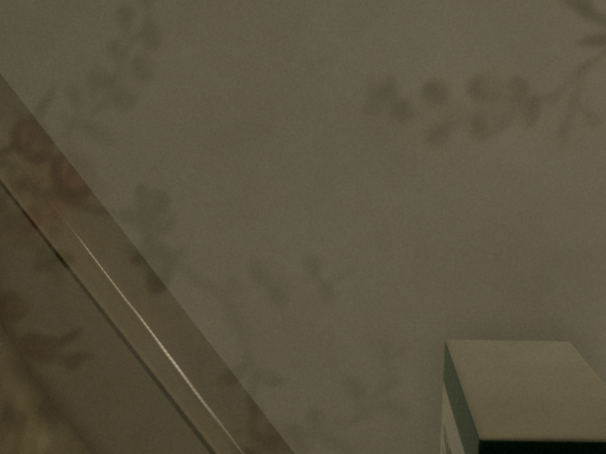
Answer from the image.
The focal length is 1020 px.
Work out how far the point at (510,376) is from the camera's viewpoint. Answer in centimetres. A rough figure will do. The point at (510,376) sits 16cm from the camera.
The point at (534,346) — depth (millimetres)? The point at (534,346) lies at roughly 179mm from the camera.
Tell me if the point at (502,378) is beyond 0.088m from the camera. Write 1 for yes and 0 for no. 1
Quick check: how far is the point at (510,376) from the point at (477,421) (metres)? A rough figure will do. The Euclidean distance from the point at (510,376) to the point at (477,421) measures 0.02m.
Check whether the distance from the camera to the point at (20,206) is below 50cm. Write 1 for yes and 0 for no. 1
